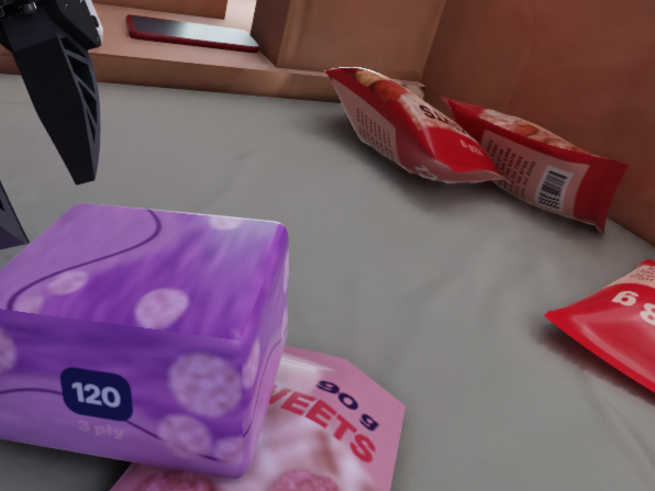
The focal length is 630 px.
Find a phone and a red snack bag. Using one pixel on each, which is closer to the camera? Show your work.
Phone: pixel (213, 38), depth ~ 77.7 cm
Red snack bag: pixel (381, 103), depth ~ 61.5 cm
Comparison: 61.5 < 77.7
Answer: red snack bag
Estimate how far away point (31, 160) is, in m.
0.50
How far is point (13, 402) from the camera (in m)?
0.26
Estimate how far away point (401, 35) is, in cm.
78.0
